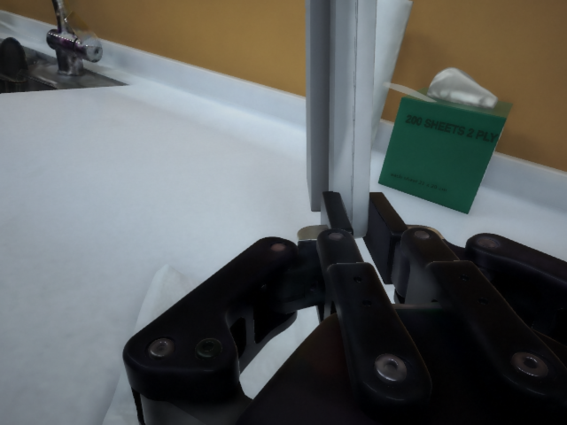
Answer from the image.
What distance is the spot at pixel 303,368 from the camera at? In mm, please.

80 mm

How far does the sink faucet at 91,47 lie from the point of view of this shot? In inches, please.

32.0 in

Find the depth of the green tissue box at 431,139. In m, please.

0.467 m

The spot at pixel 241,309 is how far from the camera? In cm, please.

10.0 cm

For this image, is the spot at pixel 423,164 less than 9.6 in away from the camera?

no

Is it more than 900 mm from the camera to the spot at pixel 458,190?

no

